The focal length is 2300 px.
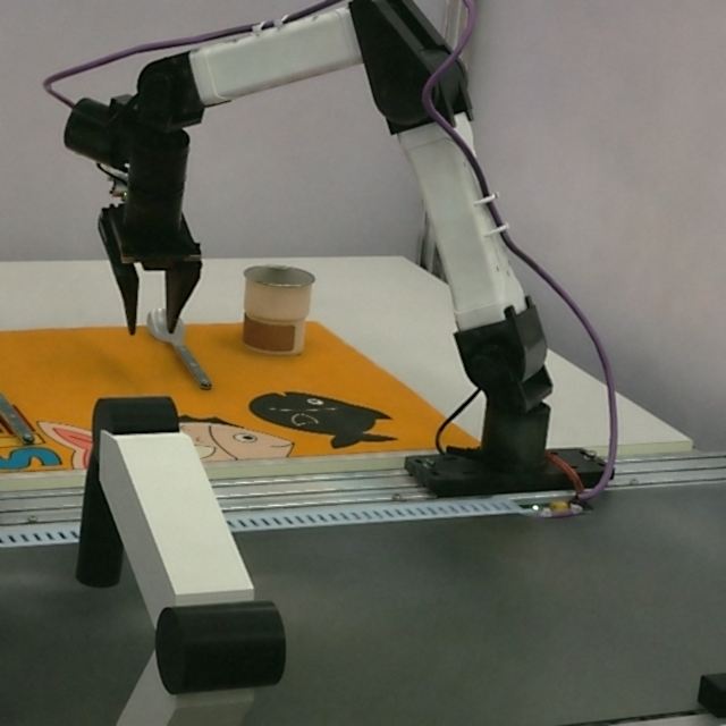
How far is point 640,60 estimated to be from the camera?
254.8 cm

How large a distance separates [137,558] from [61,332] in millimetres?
1252

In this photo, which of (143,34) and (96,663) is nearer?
(96,663)

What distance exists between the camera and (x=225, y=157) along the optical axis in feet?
9.32

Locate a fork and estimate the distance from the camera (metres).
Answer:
(20, 431), 2.149 metres

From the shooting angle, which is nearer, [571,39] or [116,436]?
[116,436]

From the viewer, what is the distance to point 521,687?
1734mm

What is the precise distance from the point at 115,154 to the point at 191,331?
0.33 metres

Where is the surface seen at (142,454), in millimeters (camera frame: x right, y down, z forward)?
(-123, 51, 1280)

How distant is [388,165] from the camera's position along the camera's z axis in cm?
293.9

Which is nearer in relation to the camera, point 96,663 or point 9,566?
point 96,663

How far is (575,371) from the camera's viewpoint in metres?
2.56

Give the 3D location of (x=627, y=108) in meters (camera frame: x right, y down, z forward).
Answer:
(0.297, -0.285, 2.574)

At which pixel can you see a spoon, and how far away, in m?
(199, 374), 2.371 m

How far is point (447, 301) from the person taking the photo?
2785 mm

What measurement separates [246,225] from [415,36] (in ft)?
2.46

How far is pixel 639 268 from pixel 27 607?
100.9 centimetres

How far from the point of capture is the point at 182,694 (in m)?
1.21

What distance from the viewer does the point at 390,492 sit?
6.974ft
